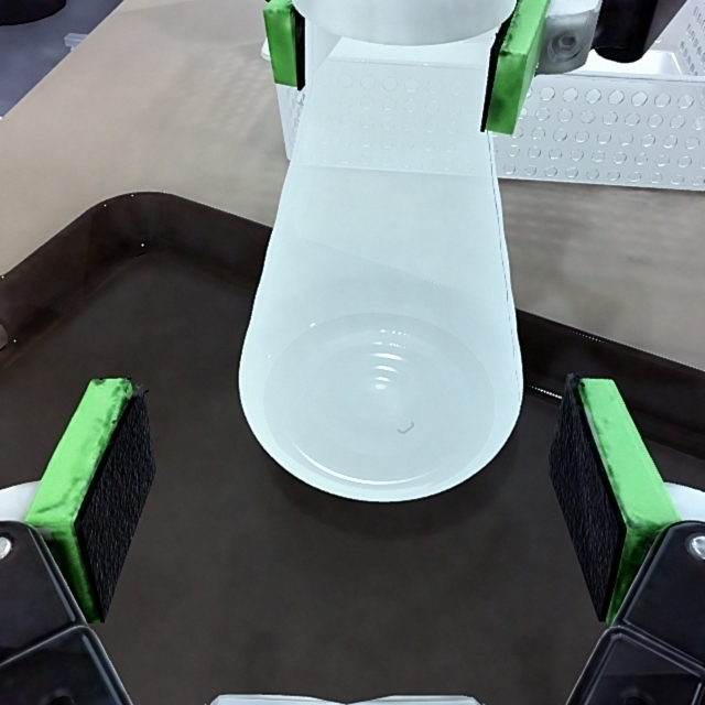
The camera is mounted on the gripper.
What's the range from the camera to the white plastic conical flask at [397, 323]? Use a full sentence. By my estimate, the white plastic conical flask at [397, 323] is 8.1 inches from the camera.
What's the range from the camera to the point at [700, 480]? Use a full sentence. By my estimate, the point at [700, 480] is 11.5 inches from the camera.
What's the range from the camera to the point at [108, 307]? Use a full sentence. By my estimate, the point at [108, 307] is 14.2 inches from the camera.
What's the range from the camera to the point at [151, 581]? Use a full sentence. By my estimate, the point at [151, 581] is 10.2 inches from the camera.
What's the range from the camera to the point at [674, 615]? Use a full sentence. By my estimate, the point at [674, 615] is 3.4 inches from the camera.
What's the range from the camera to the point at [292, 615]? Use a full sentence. By my estimate, the point at [292, 615] is 9.9 inches from the camera.
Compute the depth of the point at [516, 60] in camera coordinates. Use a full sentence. The point at [516, 60] lies at roughly 6.6 inches from the camera.
